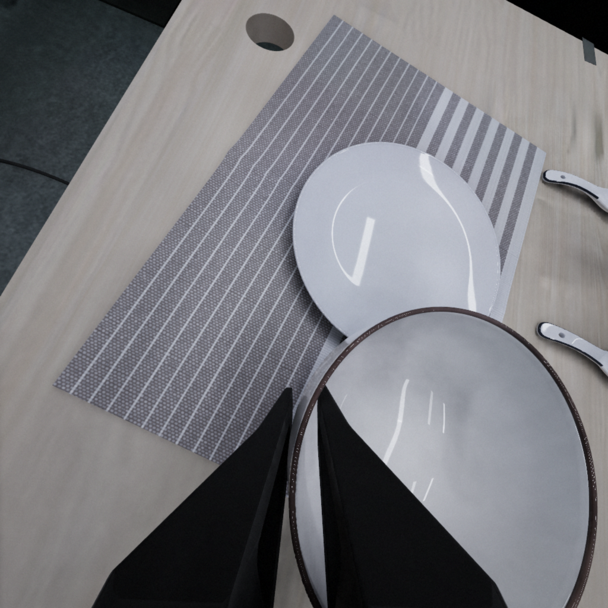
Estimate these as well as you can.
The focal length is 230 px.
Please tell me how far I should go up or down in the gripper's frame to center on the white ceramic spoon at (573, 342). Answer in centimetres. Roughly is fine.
4 cm down
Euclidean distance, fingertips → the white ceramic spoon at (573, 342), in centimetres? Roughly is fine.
29 cm
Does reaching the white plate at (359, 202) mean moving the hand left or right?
right
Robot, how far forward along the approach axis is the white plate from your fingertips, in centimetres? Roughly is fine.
15 cm
